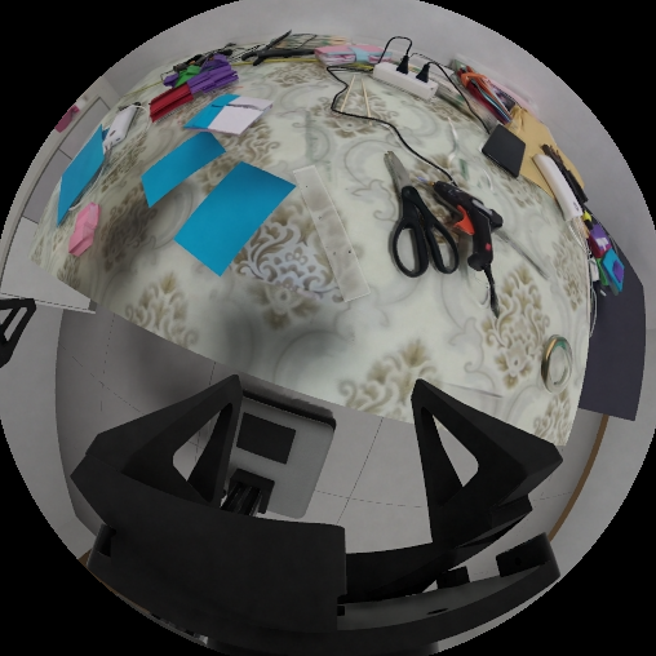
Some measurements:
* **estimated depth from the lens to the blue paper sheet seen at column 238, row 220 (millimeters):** 257
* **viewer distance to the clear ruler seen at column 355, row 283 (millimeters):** 248
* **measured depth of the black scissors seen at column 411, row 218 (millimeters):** 245
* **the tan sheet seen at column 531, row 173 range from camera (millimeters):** 271
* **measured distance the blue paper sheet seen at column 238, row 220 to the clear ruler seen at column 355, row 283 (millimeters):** 166
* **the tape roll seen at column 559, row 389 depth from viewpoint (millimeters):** 236
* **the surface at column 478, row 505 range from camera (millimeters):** 47
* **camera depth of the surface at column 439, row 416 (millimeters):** 82
